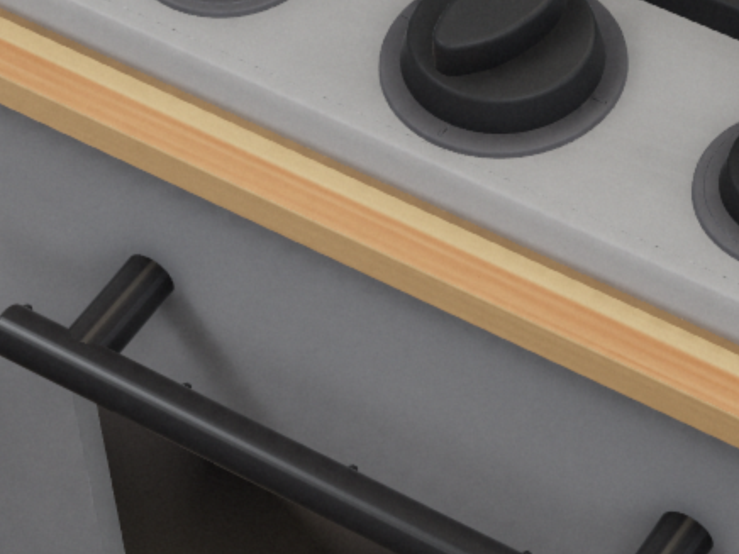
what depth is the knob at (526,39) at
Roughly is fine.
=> It's roughly 33 inches from the lens.
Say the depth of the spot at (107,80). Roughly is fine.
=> The depth is 34 inches.
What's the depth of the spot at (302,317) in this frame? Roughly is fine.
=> Estimated at 35 inches.
